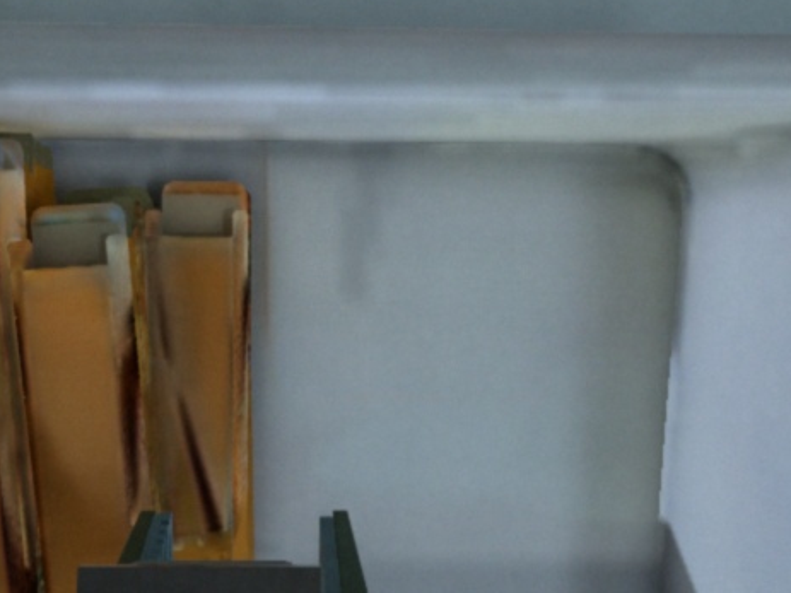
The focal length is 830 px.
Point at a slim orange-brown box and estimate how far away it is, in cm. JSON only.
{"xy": [108, 426], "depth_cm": 22.7}
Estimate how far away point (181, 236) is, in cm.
24.8
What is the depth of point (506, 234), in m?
0.263
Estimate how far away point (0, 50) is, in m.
0.167
